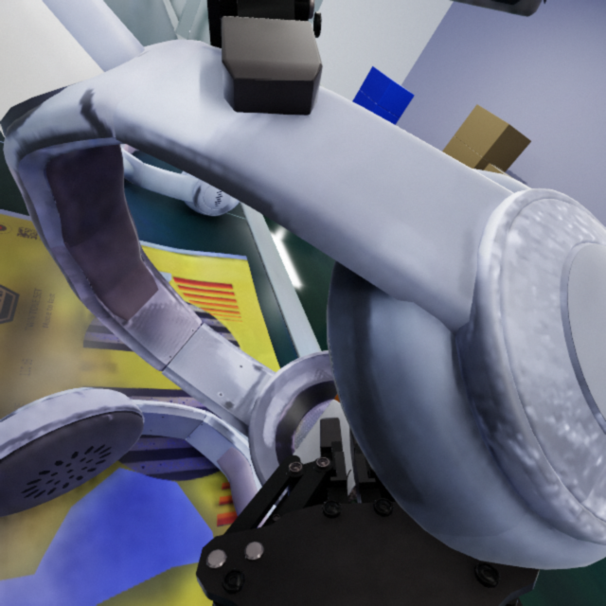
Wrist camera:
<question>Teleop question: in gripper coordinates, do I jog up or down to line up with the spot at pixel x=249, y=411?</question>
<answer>Down.</answer>
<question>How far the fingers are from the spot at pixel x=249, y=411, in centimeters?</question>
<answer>About 5.6 centimeters.</answer>
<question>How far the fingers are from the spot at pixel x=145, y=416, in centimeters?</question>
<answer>About 16.7 centimeters.</answer>
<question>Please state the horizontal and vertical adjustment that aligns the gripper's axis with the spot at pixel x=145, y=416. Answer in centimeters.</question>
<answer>12.9 centimeters to the left, 6.2 centimeters down.</answer>
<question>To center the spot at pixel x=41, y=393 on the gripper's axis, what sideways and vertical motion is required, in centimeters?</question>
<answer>21.4 centimeters to the left, 5.7 centimeters down.</answer>
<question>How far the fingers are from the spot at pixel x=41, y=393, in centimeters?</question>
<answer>About 24.6 centimeters.</answer>
